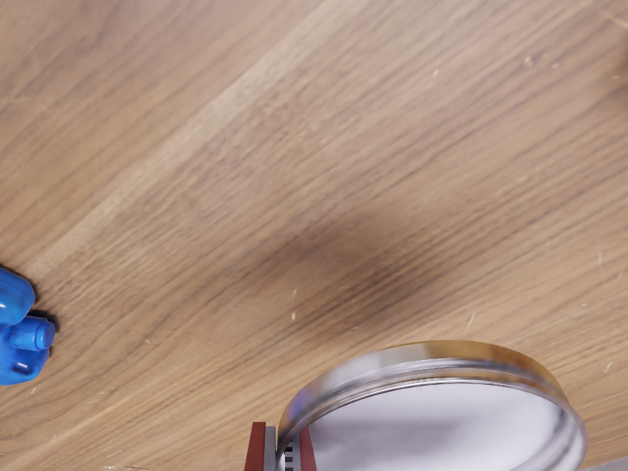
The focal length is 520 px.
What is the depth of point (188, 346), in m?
0.32
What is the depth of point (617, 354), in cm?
29.2
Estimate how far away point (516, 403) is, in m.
0.15
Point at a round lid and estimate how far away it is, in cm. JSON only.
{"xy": [378, 435], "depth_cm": 15.9}
